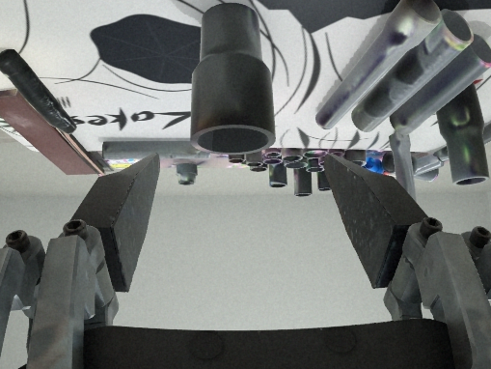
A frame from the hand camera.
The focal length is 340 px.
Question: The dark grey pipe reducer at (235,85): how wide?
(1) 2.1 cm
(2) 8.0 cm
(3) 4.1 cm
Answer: (3) 4.1 cm

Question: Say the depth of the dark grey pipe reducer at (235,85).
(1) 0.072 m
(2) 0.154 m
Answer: (2) 0.154 m

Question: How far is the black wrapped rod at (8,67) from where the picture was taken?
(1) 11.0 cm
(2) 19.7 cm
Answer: (2) 19.7 cm

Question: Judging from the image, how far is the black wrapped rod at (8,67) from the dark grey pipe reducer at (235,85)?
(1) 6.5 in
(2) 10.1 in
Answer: (1) 6.5 in

